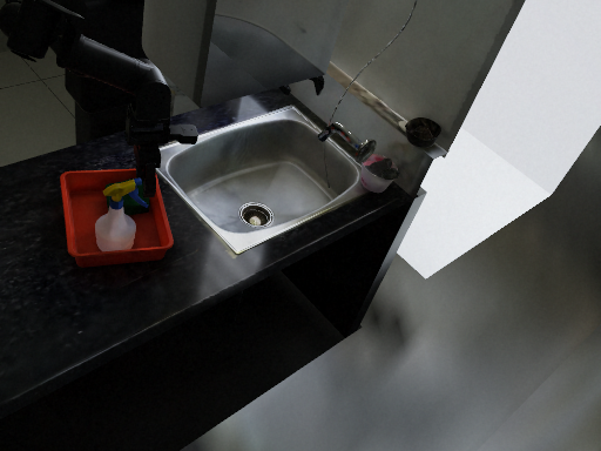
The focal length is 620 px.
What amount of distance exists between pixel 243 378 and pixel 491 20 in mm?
1462

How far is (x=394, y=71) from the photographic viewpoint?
191.8cm

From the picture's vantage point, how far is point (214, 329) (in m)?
2.387

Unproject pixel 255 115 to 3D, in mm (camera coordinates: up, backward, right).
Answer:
(368, -2069, -152)

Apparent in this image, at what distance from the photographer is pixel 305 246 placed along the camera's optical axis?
1701mm

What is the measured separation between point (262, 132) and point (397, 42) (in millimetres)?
526

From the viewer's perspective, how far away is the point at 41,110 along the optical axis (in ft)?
9.964

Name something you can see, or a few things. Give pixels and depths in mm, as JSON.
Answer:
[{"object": "dark bowl", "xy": [419, 127], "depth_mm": 1859}, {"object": "plastic tub", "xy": [377, 184], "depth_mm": 1891}, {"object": "white spray bottle", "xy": [113, 229], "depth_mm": 1478}, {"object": "steel sink", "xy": [276, 176], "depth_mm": 2158}, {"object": "chrome wall faucet", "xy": [366, 152], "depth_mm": 1580}]

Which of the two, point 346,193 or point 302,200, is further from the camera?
point 302,200

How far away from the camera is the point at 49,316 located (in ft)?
4.492

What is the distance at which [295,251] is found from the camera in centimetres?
167.7

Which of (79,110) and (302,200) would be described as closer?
(79,110)

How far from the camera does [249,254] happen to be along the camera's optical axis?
163.3cm

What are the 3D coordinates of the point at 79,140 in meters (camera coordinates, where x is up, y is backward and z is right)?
(0.273, -1.977, -0.709)

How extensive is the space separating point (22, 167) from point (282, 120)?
0.834 m

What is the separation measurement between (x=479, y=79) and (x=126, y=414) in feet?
5.067

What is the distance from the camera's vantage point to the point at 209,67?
1088 mm

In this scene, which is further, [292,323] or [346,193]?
[292,323]
